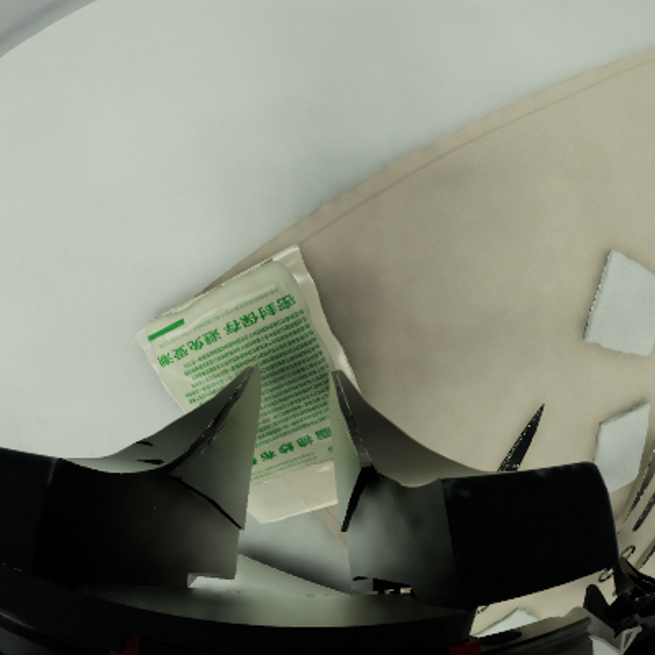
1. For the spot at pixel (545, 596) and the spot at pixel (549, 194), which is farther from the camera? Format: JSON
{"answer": "spot at pixel (545, 596)"}
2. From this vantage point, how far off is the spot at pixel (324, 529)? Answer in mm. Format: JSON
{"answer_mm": 209}
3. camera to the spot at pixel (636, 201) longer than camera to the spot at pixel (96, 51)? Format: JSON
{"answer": true}
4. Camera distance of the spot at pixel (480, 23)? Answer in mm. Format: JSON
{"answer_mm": 134}
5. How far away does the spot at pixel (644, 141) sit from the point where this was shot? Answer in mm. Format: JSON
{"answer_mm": 148}
